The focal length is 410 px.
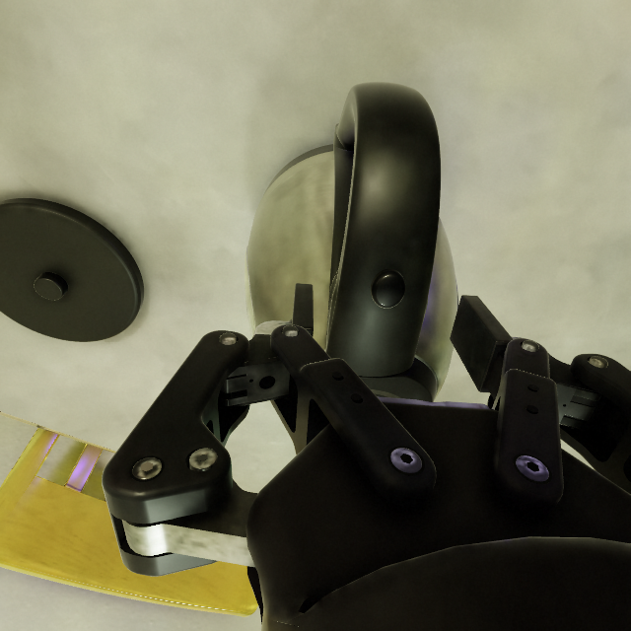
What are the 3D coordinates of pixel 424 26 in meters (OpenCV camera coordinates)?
(0.075, -0.199, 0.280)

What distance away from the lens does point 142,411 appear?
1.789ft

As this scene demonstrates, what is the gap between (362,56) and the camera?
29.1cm

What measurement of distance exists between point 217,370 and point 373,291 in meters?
0.08

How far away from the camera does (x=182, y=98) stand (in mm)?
308

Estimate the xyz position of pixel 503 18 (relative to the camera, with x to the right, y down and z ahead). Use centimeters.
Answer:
(12.8, -20.3, 27.7)

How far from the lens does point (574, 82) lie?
0.989ft

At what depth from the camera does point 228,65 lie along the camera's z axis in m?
0.29

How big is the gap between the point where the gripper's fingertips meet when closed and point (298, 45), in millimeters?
220

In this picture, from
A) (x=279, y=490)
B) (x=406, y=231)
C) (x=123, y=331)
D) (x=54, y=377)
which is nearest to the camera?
(x=279, y=490)

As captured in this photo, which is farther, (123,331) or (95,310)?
(123,331)

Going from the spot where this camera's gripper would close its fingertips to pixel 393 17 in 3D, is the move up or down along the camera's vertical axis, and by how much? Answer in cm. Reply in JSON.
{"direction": "up", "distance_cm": 19.8}

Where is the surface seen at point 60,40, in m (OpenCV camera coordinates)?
(-0.179, -0.192, 0.285)

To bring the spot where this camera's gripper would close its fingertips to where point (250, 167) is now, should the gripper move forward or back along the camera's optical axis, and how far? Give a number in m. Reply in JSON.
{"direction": "forward", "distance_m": 0.165}

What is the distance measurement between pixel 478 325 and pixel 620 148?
297 mm

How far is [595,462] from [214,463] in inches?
4.32

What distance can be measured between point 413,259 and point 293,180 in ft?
0.50

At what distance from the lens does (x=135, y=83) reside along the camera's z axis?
302 millimetres

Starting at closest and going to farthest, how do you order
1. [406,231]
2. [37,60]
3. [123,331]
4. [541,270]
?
1. [406,231]
2. [37,60]
3. [541,270]
4. [123,331]

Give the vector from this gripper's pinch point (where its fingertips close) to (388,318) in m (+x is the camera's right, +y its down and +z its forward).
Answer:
(0.003, 0.006, 0.000)

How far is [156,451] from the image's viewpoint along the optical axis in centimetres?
8.1

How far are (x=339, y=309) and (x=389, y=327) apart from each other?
0.078 ft

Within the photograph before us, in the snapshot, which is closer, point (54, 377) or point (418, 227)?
point (418, 227)

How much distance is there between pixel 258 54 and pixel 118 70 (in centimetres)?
10.3

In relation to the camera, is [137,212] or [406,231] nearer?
[406,231]

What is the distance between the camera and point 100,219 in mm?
370

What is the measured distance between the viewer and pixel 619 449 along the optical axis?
0.11m
